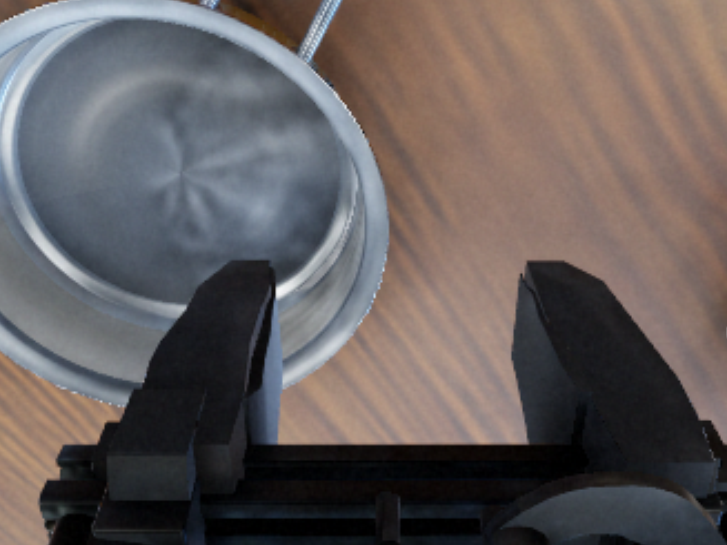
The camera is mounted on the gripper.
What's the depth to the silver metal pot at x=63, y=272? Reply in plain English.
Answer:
Around 8.0 inches.
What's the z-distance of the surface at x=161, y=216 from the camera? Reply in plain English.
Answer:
That's 7.7 inches.
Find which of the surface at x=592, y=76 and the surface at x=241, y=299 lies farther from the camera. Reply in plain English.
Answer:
The surface at x=592, y=76 is farther.
